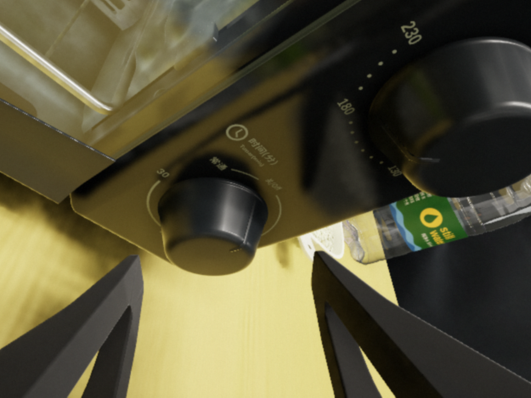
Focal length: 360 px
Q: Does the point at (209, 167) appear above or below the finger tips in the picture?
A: In the picture, the point at (209, 167) is above the finger tips.
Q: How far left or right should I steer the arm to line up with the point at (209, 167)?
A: 0.5 cm to the left, roughly.
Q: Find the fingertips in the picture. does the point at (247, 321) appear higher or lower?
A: In the picture, the point at (247, 321) appears lower than the fingertips.
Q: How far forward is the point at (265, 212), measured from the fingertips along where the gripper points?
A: Still 1.0 cm.
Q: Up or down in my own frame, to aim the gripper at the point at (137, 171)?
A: The gripper should go up.
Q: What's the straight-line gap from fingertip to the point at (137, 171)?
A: My estimate: 4.1 cm.
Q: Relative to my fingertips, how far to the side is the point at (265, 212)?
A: It's 1.3 cm to the right.
